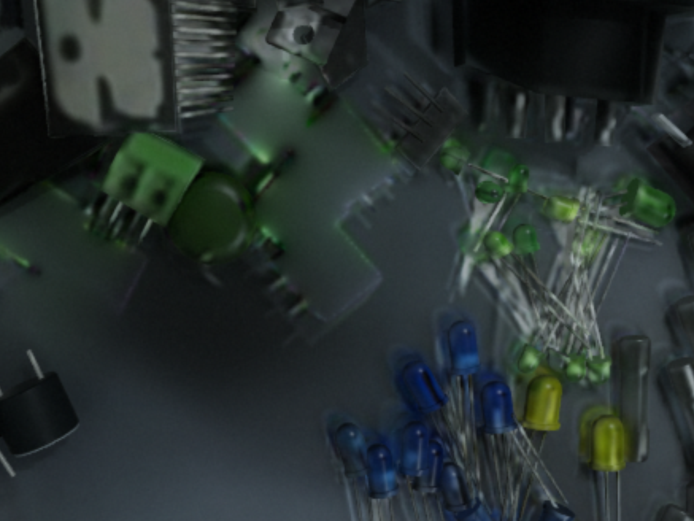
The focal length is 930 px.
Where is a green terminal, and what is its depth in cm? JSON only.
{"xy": [137, 170], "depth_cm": 14.4}
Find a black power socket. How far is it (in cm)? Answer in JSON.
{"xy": [609, 21], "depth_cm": 13.2}
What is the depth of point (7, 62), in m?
0.143
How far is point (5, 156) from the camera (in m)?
0.145
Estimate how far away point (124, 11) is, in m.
0.140
